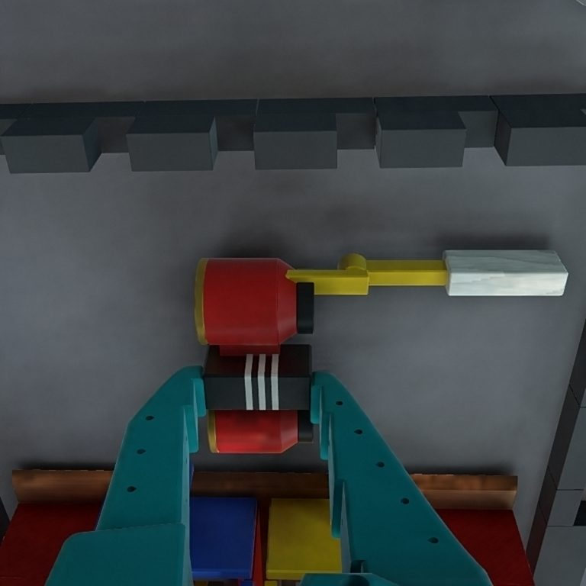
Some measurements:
1. Determine whether the twin red cylinders at (260, 310) is positioned at a distance of less than 7.2 cm from the camera. (yes/no)
No.
2. How much deeper does point (89, 477) sit in the image than point (247, 85)? No need to be exact.
6 cm.
3. As seen in the photo, which lies farther from the camera: point (99, 272) or point (545, 499)?
Point (545, 499).
4. the depth at point (246, 542)? No need to be exact.
19 cm.
5. Depth of point (319, 123) from the viewer? No need to be exact.
13 cm.
